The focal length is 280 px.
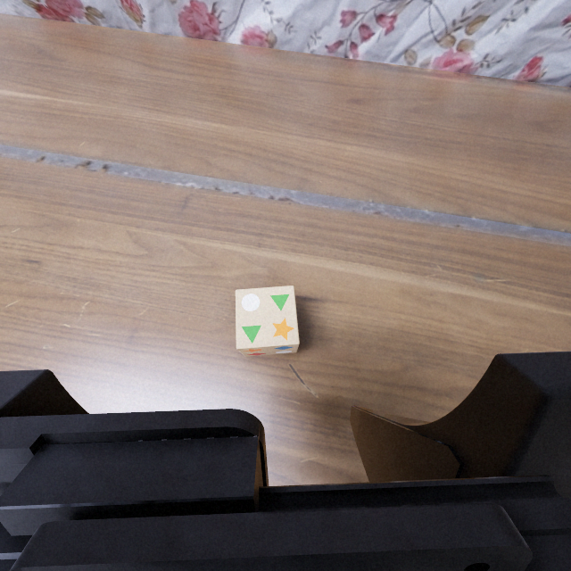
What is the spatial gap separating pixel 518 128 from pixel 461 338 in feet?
1.021

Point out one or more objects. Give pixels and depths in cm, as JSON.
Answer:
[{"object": "cube", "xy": [266, 319], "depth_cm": 21.9}]

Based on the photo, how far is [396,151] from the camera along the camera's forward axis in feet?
1.145

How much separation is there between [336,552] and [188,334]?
25.9 cm

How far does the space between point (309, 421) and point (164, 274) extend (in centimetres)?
20.1

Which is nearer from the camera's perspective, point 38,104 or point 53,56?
point 38,104

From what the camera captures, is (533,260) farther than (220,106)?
No

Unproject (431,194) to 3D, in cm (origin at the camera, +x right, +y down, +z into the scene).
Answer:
(17.2, -10.7, 32.4)

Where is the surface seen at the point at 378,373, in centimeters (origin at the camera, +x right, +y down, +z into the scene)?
(8.5, 8.0, 25.2)

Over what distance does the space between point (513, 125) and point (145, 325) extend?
1.688ft

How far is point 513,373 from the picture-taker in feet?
0.159

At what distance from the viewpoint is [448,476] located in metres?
0.067

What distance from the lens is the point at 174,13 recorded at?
1.332ft

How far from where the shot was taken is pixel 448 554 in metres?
0.026

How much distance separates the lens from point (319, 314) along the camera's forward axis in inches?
10.68

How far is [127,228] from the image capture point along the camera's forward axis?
0.306 m

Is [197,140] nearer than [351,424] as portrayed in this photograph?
No

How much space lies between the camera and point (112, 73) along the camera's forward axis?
15.77 inches
